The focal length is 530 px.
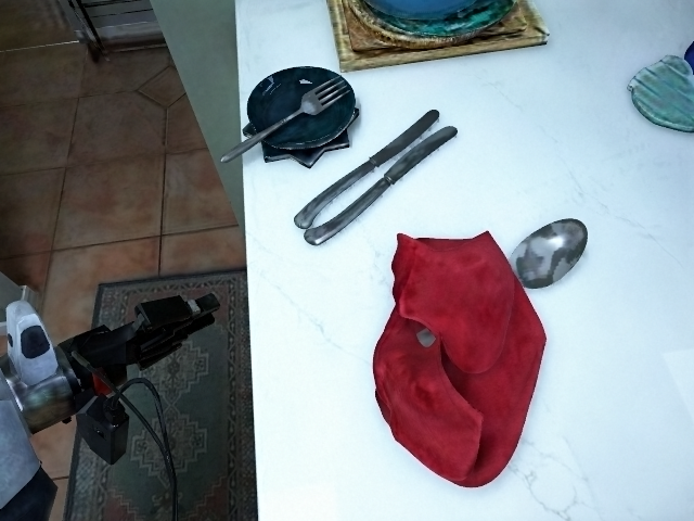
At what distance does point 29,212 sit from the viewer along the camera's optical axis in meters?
1.771

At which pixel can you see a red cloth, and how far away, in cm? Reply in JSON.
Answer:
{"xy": [464, 407], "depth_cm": 38.2}

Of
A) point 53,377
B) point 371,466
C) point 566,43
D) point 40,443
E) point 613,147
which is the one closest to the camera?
point 371,466

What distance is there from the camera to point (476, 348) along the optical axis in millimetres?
474

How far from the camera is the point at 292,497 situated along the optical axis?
1.445ft

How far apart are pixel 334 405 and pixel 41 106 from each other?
2.063 meters

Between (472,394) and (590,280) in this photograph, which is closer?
(472,394)

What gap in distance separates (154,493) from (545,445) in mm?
1142

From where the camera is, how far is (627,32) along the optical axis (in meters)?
0.712

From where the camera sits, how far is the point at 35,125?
1.978 meters

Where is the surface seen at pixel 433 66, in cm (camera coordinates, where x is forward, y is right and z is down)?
(69.6, 11.3, -25.5)

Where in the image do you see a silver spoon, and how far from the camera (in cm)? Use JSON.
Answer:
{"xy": [553, 245], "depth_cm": 53.7}

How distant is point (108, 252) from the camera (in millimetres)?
1674

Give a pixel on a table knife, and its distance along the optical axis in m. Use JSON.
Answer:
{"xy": [332, 229], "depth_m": 0.565}

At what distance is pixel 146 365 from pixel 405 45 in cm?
51.7

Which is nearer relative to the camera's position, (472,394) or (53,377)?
(472,394)

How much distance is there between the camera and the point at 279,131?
0.626 m

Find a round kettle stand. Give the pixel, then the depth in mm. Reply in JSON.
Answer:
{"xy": [418, 41], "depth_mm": 668}

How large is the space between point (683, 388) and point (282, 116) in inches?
19.80

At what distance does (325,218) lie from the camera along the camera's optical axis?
1.908ft

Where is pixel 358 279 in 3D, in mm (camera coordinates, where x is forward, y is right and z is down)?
(541, 12, 19)
